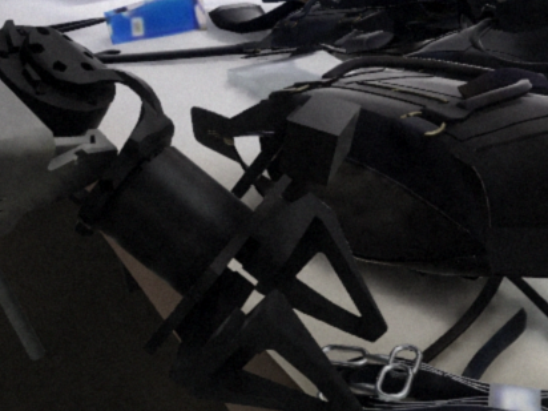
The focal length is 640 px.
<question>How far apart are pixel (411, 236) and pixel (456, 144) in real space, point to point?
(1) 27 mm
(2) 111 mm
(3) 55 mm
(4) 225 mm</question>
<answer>2</answer>
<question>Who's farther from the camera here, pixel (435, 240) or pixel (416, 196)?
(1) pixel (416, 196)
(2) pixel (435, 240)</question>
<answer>2</answer>
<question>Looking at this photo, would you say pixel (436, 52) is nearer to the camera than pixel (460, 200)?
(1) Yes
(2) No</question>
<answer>2</answer>
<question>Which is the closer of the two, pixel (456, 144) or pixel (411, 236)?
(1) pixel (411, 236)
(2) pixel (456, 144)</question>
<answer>2</answer>
